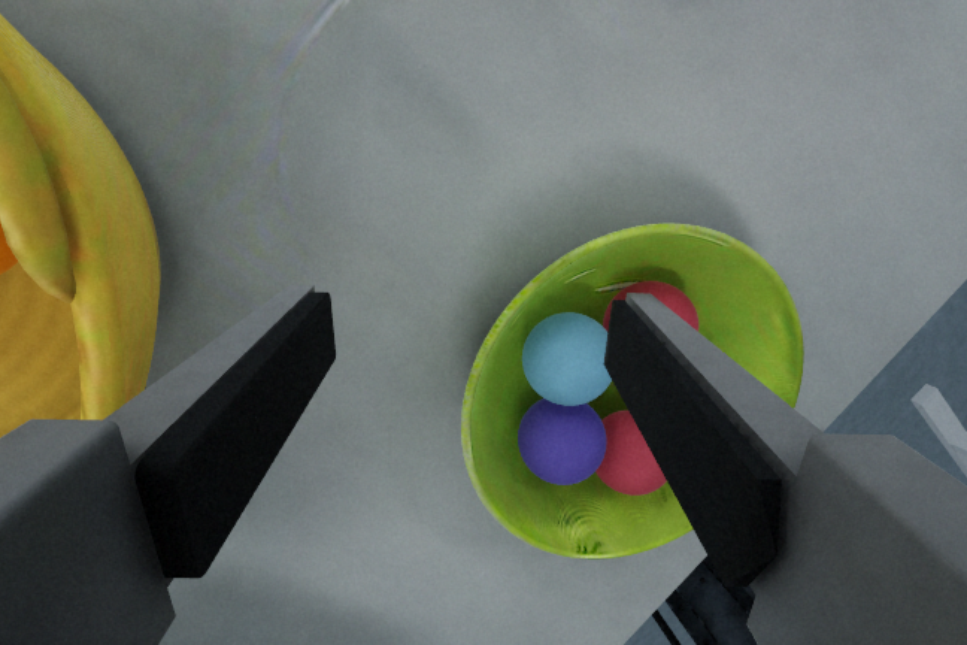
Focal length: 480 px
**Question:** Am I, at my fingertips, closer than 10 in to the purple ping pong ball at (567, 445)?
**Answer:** yep

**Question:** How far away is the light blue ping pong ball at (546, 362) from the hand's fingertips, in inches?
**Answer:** 4.4 in

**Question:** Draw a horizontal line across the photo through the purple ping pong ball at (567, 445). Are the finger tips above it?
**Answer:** yep

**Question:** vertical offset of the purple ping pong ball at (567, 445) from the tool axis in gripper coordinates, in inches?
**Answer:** down 3.5 in

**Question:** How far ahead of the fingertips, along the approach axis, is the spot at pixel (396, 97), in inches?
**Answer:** 4.8 in

